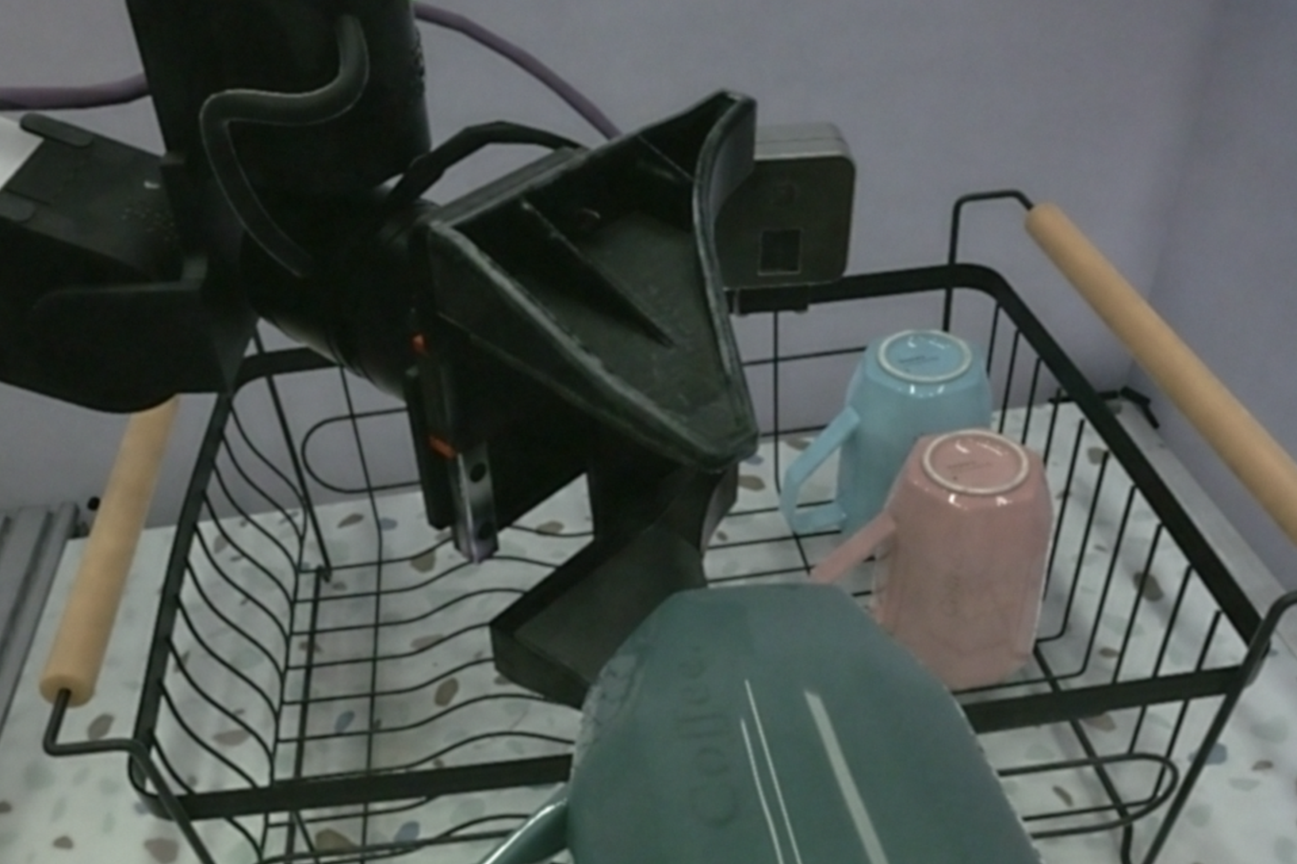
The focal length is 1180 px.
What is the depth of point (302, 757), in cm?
60.1
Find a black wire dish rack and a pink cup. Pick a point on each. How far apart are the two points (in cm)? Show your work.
Black wire dish rack: pixel (121, 526), depth ~ 47.1 cm
Pink cup: pixel (994, 505), depth ~ 52.5 cm
Offset across the image ~ 36.9 cm
Depth offset = 52.5 - 47.1 = 5.4 cm
Total distance = sqrt(offset across the image**2 + depth offset**2) = sqrt(36.9**2 + 5.4**2) = 37.3 cm
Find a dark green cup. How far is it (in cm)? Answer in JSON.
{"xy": [853, 841], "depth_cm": 16.7}
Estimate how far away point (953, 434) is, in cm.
56.0
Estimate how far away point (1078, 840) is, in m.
0.548
